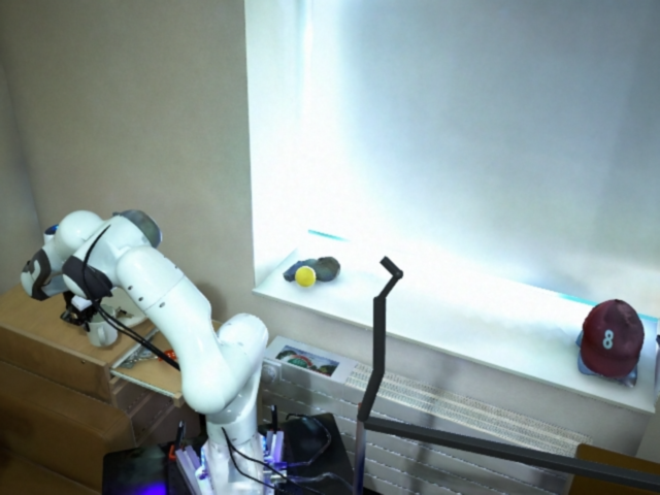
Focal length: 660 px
Prompt: Based on this photo, what's the distance between the point at (56,91) and the dark red cap near (611,353)?
(A) 1.3 meters
(B) 1.9 meters
Response: (B) 1.9 meters

Prompt: 4 meters — is the point at (301,172) closer than that to the camera?
(A) Yes
(B) No
Response: (A) Yes

Prompt: Tell me: the point at (56,91) or the dark red cap near (611,353), which is nearer the camera?
(A) the point at (56,91)
(B) the dark red cap near (611,353)
Response: (B) the dark red cap near (611,353)

Prompt: How far are the point at (301,172) and the point at (143,465) from each other?
(A) 1.1 meters
(B) 0.5 meters
Response: (A) 1.1 meters

Prompt: How far is the point at (443,488) to the point at (444,381)?
(A) 0.2 meters
(B) 0.1 meters
(C) 0.4 meters
Response: (C) 0.4 meters

